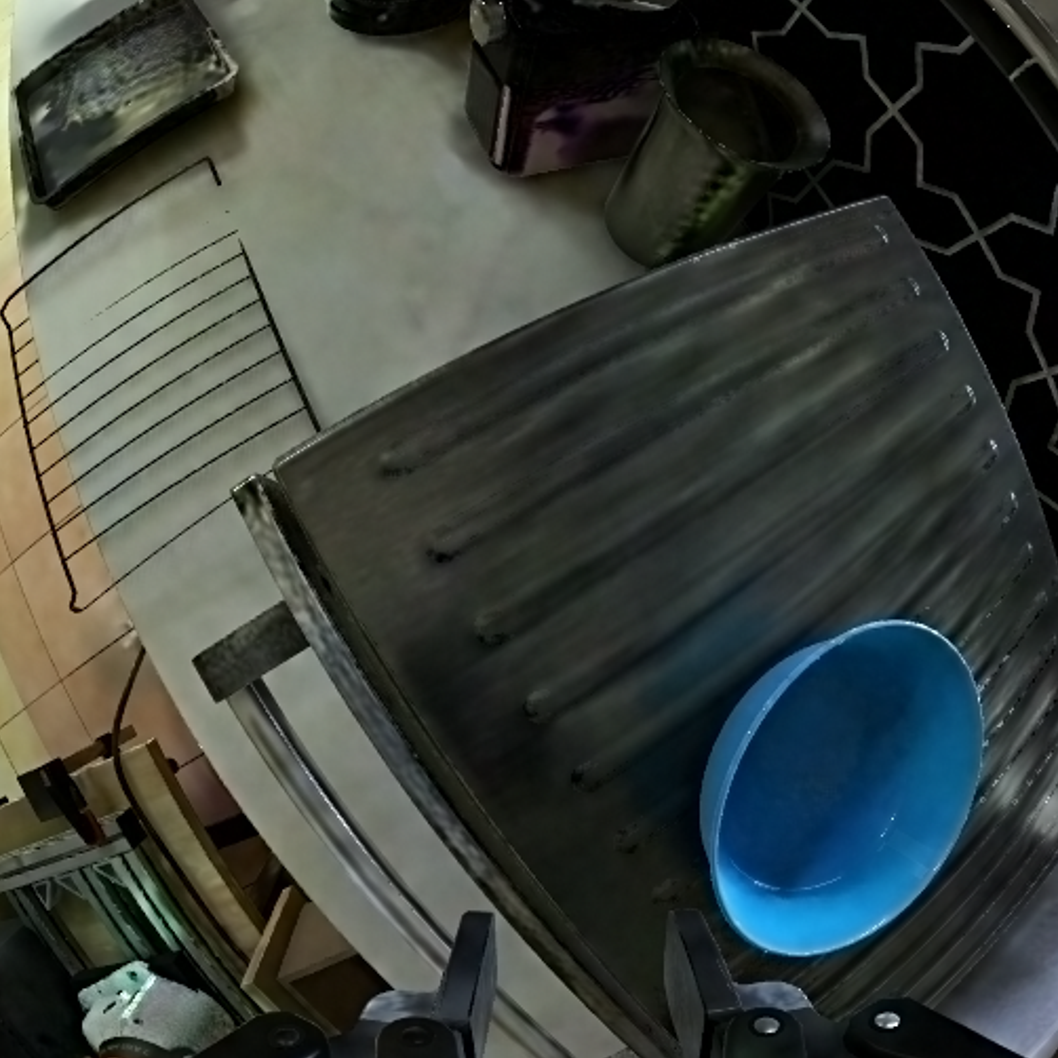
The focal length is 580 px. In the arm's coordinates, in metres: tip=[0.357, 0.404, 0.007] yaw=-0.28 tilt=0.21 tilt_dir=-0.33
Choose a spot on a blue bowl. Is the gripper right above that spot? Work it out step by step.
Blue bowl: at (882, 778)
Spot straight below the gripper: (535, 830)
Offset right in the image ~ 0.138 m
Offset up in the image ~ -0.001 m
Image right, in the arm's axes = (cos(yaw), sin(yaw)) = (cos(-0.28), sin(-0.28)) = (0.961, -0.276)
Image up, in the arm's axes = (-sin(yaw), cos(yaw)) = (0.276, 0.961)
Move = offset right * image right + offset up * image up = 0.138 * (0.961, -0.276) + (-0.001) * (0.276, 0.961) = (0.132, -0.039) m
New position = tip + move = (0.357, 0.404) + (0.132, -0.039) = (0.489, 0.365) m
Length of the move = sqrt(0.132**2 + (-0.039)**2) = 0.138 m
Lined up (within 0.02 m)? 0.138 >= 0.02, so no
